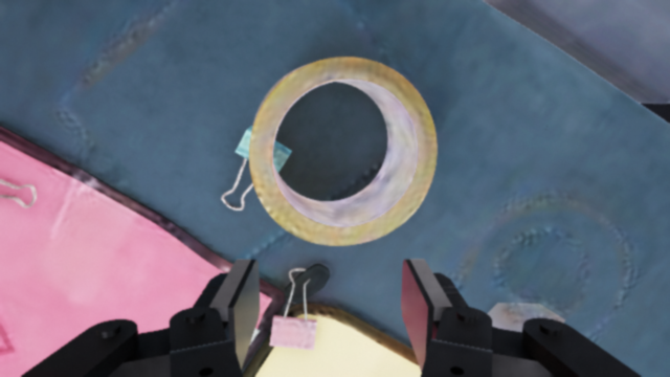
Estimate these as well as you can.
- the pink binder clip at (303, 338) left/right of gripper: left
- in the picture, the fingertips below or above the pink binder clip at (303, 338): above
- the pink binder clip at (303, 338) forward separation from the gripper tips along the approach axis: 13.6 centimetres
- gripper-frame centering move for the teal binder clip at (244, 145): 5.4 centimetres to the left and 3.2 centimetres up
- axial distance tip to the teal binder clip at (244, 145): 14.1 centimetres
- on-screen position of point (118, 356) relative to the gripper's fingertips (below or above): below
